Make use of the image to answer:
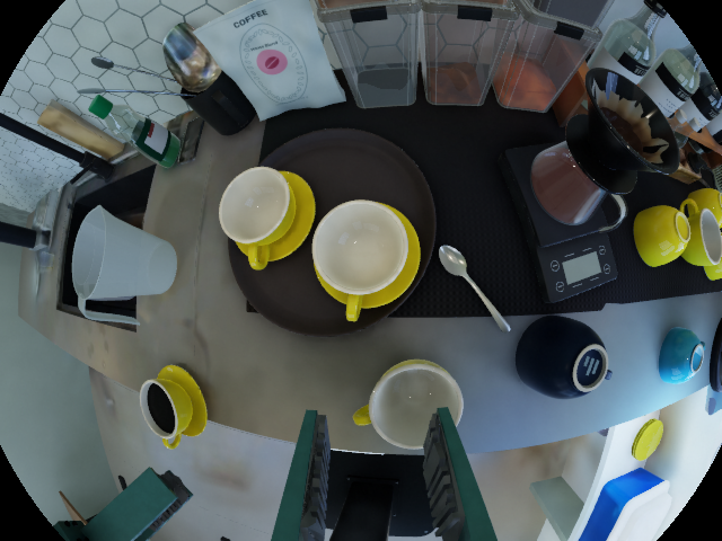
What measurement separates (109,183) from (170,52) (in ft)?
1.59

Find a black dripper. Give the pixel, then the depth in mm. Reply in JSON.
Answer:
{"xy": [597, 151], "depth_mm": 166}

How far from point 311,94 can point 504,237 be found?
33.7 cm

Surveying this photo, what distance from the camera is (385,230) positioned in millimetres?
305

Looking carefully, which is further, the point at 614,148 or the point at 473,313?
the point at 473,313

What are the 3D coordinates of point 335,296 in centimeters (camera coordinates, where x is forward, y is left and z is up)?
(31.5, 2.9, -3.0)

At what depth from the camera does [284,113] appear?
0.39 metres

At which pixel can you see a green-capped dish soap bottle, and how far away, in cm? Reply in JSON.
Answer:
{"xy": [138, 125], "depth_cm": 31.5}

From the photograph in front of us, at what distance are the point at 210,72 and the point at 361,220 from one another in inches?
13.87

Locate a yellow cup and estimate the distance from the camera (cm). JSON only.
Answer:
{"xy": [372, 259], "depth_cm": 31.6}

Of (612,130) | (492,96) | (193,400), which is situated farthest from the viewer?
(193,400)

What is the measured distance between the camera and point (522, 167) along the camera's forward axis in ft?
0.95

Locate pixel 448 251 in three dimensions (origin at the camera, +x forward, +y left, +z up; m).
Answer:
(0.318, -0.104, 0.022)

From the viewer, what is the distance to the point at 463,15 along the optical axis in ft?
0.58

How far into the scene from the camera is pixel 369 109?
363 mm

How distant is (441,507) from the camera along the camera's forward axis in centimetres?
6.0

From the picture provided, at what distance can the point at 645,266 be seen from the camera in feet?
0.86

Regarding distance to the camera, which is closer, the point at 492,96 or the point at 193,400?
the point at 492,96

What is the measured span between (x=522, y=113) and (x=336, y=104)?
289 millimetres

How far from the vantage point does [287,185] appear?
0.954 ft
